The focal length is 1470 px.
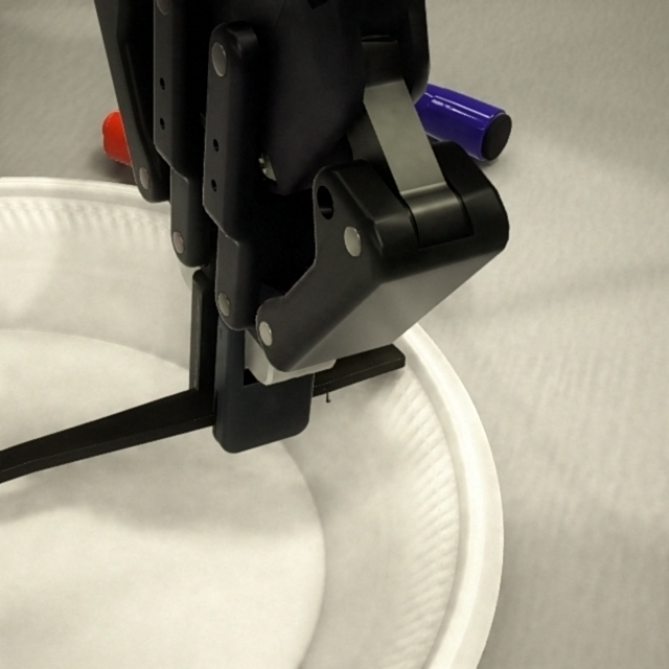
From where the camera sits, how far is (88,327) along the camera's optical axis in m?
0.393

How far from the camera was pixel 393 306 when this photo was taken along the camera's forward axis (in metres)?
0.262

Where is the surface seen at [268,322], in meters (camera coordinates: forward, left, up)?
(0.283, 0.013, 0.002)

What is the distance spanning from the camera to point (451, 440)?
0.336 meters

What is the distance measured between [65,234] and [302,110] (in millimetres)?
155

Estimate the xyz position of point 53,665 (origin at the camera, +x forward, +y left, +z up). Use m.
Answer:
(0.310, 0.059, -0.070)

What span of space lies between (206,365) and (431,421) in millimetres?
54

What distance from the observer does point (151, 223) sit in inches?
15.48

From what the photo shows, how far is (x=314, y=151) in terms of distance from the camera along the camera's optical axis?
261 mm

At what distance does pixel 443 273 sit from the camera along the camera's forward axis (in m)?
0.251

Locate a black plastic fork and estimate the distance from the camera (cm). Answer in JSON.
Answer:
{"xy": [29, 457], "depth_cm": 31.3}

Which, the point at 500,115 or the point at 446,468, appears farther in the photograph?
the point at 500,115

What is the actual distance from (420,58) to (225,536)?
0.138 m

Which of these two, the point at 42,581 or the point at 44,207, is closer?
the point at 42,581

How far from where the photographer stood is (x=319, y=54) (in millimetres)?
244

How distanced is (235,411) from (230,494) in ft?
0.123

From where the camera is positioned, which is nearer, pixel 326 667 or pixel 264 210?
pixel 264 210

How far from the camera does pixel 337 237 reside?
24.9cm
